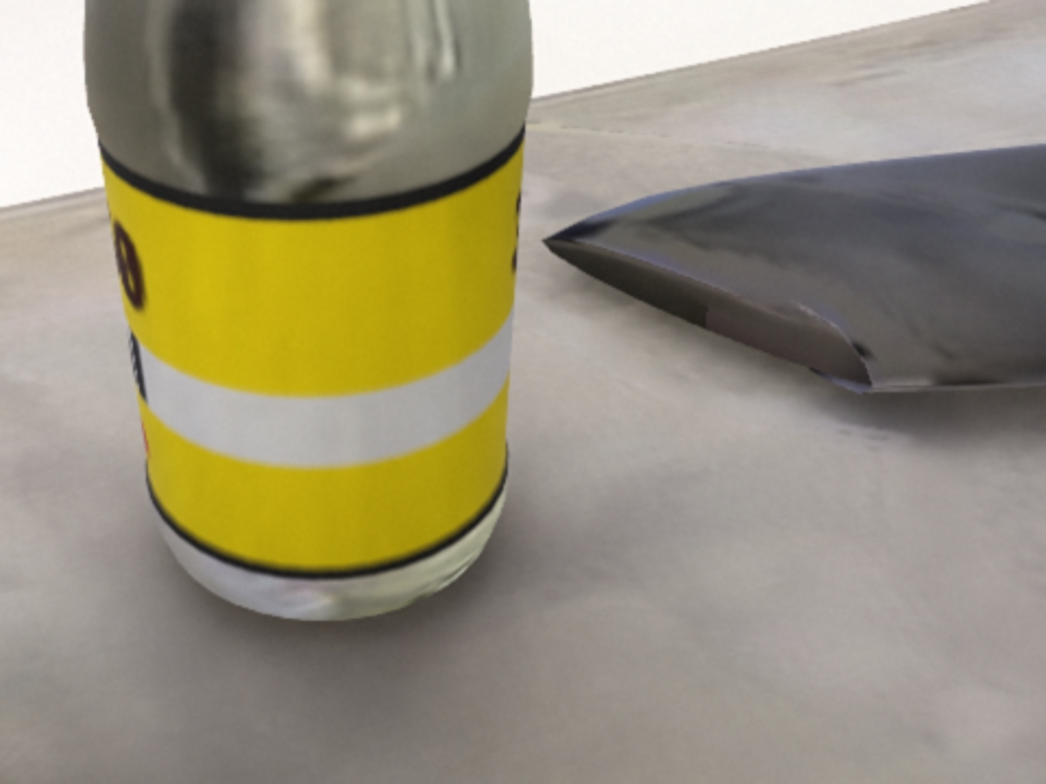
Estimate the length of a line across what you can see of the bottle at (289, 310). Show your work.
Physical size ~ 6.4 cm
Edges: (124, 310), (513, 310)
Size in pixels = 513 - 124 = 389 px
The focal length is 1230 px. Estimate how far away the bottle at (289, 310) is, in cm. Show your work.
Depth = focal length * physical size / size in pixels = 1230 * 6.4 / 389 = 20.2 cm
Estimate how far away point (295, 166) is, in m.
0.168
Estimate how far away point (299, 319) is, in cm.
18.3
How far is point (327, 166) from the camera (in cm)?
16.8
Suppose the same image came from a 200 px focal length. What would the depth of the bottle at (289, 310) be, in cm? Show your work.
Depth = focal length * physical size / size in pixels = 200 * 6.4 / 389 = 3.3 cm
